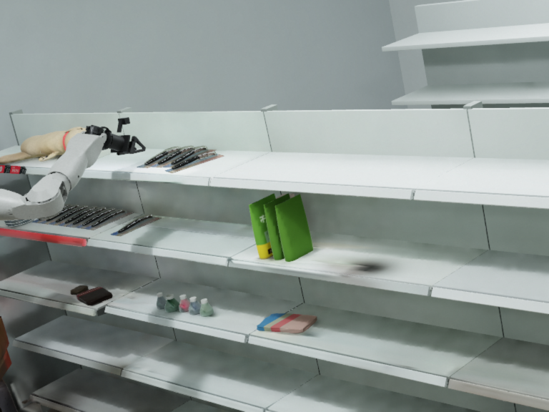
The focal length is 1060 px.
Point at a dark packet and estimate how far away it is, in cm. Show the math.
Location: (101, 296)
Edge pixels: (80, 301), (107, 291)
Size in the image = sqrt((107 - 80)^2 + (301 - 291)^2) = 29 px
Actual size ≈ 12.5 cm
Depth = focal length * actual size / size in the image = 1060 * 12.5 / 29 = 456.9 cm
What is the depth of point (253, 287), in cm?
422.6
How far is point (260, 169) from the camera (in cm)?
363.8
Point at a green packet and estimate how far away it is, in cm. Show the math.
Location: (293, 218)
Edge pixels: (286, 200), (300, 257)
Size in the image = sqrt((300 - 286)^2 + (257 - 200)^2) = 59 px
Actual size ≈ 20.1 cm
Depth = focal length * actual size / size in the image = 1060 * 20.1 / 59 = 361.1 cm
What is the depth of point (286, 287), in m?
4.079
